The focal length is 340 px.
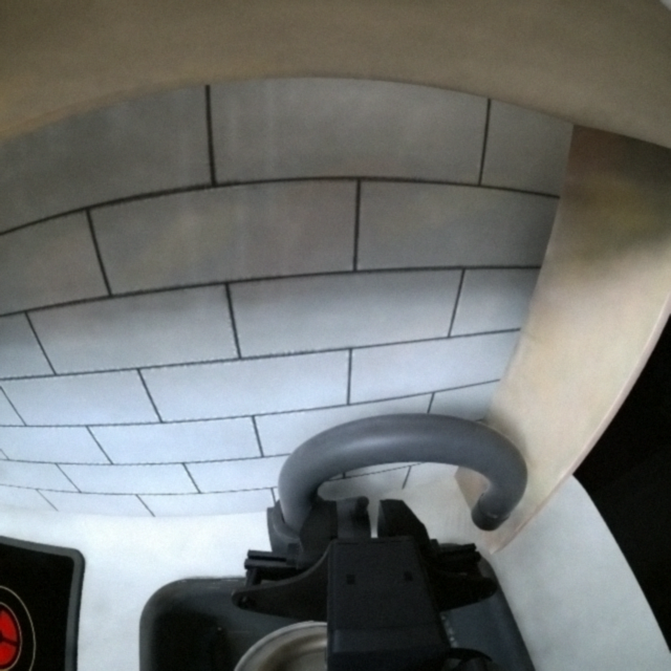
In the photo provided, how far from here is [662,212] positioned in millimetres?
75

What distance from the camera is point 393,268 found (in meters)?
0.134

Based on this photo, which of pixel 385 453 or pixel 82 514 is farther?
pixel 82 514

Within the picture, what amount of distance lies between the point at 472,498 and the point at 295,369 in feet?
0.576

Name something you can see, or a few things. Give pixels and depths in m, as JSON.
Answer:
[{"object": "tap spout", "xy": [416, 436], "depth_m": 0.120}]

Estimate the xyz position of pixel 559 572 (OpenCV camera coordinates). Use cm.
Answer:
(16.4, 17.4, 17.1)

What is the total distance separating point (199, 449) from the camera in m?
0.176

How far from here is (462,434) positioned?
4.72 inches

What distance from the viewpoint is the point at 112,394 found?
0.470 feet

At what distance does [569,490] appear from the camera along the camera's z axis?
22.9 cm

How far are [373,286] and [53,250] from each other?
0.429 ft

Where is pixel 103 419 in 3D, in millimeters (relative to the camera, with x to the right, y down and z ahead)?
(-124, 45, 151)

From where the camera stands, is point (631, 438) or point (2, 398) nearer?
point (2, 398)

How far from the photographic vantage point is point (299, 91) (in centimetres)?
9.0

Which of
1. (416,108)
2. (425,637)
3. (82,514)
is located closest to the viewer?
(425,637)

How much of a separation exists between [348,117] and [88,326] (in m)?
0.131

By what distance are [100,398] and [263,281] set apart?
10.7cm

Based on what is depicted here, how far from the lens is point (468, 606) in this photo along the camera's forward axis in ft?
0.587
